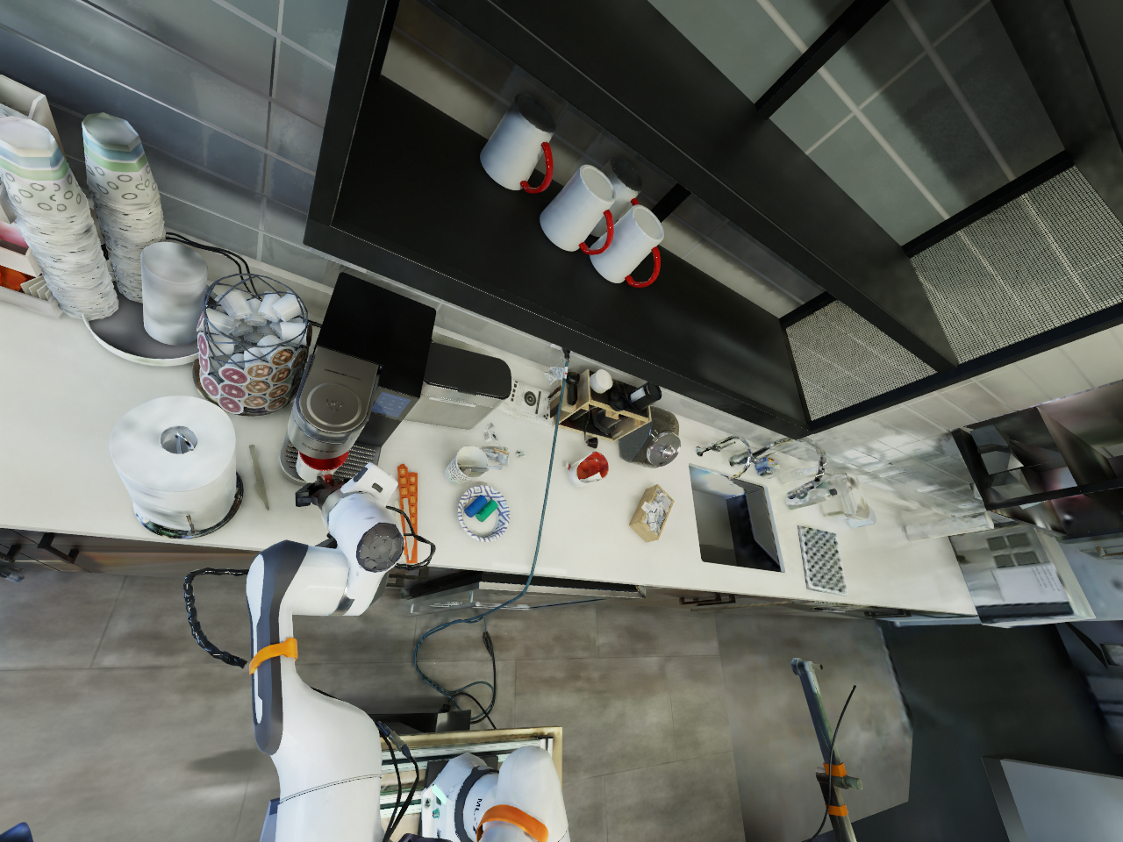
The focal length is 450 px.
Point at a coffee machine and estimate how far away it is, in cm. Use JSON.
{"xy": [366, 319], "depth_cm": 88.1}
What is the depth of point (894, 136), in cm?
77.9
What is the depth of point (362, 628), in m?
1.709
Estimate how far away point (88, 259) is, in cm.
77.7
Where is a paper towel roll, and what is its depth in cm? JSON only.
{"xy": [190, 476], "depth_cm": 63.7}
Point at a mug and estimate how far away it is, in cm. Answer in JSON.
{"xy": [518, 128], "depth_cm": 68.2}
